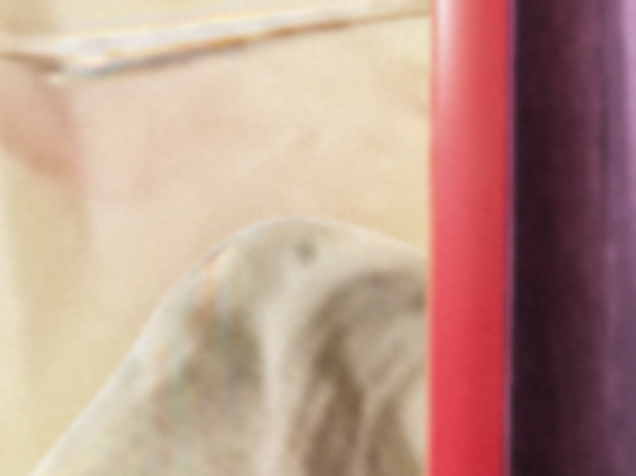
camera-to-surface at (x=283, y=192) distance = 12.6 inches
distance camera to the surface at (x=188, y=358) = 10.4 inches
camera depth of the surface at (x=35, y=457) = 11.5 inches
